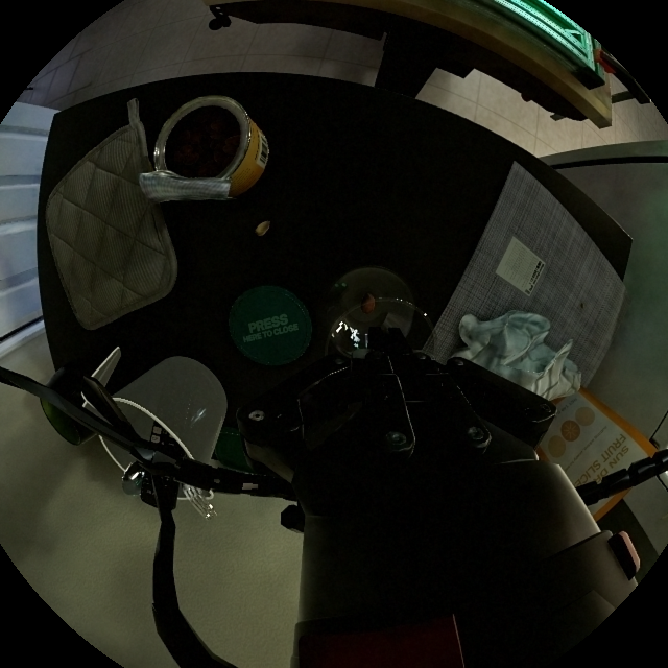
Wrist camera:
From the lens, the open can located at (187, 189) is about 15 centimetres away.
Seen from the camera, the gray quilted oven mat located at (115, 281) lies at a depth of 23 centimetres.
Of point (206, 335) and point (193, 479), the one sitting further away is point (206, 335).
